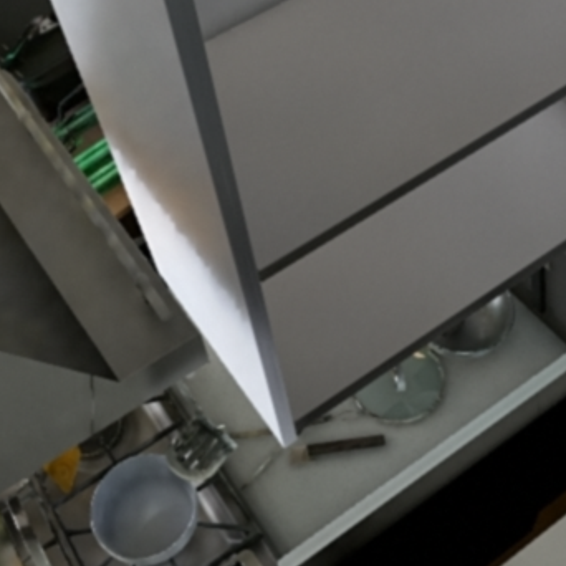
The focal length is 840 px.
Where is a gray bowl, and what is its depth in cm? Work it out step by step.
Pixel: (158, 510)
Endpoints: (106, 475), (183, 547)
Size in pixels = sqrt((183 - 106)**2 + (547 - 475)**2) = 105 px
Actual size ~ 18.1 cm
Distance = focal length * actual size / size in pixels = 840 * 18.1 / 105 = 144.8 cm
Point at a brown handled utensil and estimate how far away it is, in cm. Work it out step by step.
Pixel: (303, 452)
Endpoints: (289, 457), (383, 436)
Size in pixels = sqrt((383 - 289)**2 + (457 - 436)**2) = 96 px
Actual size ~ 17.0 cm
Distance = focal length * actual size / size in pixels = 840 * 17.0 / 96 = 148.8 cm
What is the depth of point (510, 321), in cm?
155.3
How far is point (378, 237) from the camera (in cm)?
109.3
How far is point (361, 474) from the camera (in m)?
1.466
